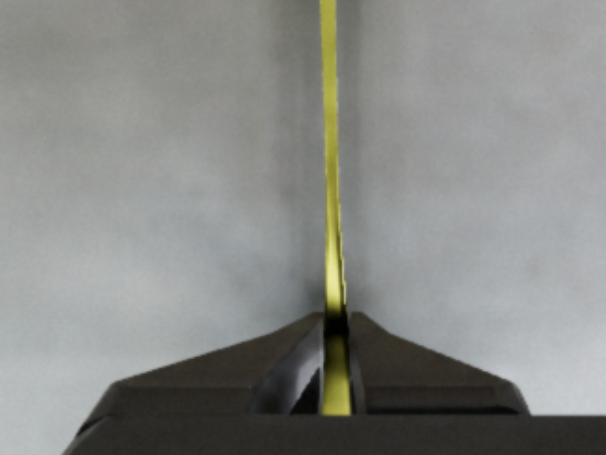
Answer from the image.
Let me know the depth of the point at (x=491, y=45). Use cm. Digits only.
13.8
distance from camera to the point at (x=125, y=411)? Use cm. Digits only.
7.4
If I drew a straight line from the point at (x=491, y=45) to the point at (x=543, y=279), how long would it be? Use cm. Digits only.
6.1
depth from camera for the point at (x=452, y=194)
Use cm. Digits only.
14.7
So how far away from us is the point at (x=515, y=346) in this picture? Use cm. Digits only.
15.6
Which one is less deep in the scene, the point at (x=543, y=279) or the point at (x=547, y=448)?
point at (x=547, y=448)
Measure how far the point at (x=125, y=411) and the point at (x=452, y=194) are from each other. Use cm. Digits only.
9.7
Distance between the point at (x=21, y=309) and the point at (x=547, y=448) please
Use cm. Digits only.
13.2
